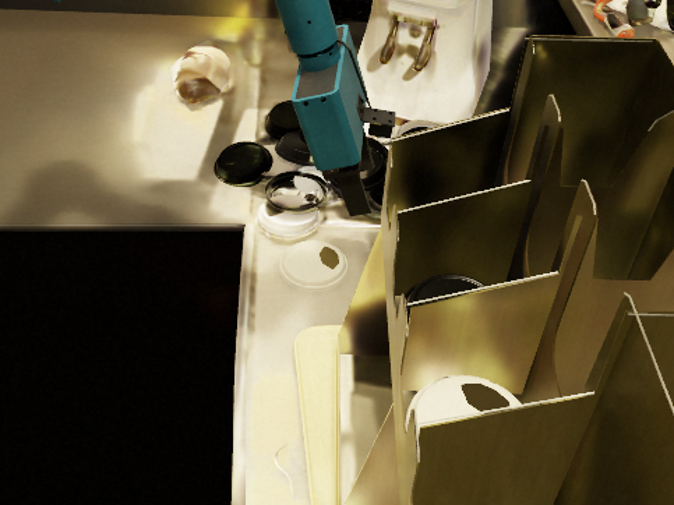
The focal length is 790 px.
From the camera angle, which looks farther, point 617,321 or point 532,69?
point 532,69

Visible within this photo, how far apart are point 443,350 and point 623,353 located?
175 millimetres

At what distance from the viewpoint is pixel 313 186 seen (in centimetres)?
114.1

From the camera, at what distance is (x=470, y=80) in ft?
4.107

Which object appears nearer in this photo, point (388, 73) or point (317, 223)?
point (317, 223)

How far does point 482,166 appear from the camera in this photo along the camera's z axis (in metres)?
0.728

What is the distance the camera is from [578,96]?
0.678 meters

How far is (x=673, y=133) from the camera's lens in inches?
23.00

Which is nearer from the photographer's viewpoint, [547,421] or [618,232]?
[547,421]

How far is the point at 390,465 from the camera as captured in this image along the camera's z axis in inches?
27.38

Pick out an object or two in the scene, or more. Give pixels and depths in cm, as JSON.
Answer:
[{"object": "white lid", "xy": [303, 272], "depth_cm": 101.0}, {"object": "black lid", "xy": [283, 147], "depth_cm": 117.9}]

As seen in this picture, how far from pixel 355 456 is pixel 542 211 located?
13.05 inches

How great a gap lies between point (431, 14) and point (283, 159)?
0.990ft

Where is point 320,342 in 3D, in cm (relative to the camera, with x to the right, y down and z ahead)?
(-2.0, 10.5, 92.4)

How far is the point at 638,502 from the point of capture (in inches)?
16.19

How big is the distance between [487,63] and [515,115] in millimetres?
716

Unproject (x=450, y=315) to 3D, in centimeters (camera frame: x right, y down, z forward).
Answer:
(8.0, 4.5, 56.7)

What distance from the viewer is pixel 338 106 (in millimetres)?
739
